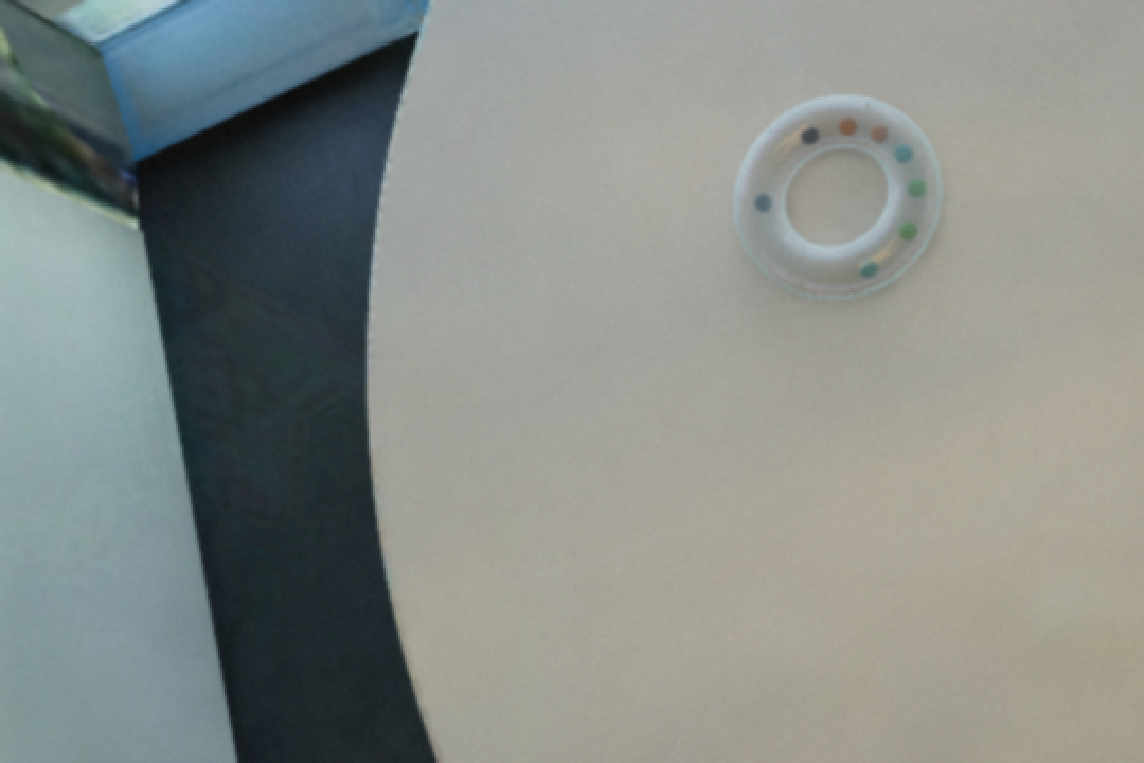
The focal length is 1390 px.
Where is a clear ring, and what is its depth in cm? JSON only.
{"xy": [837, 130], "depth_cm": 55.2}
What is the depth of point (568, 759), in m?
0.556
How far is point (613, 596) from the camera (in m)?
0.564
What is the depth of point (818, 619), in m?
0.535
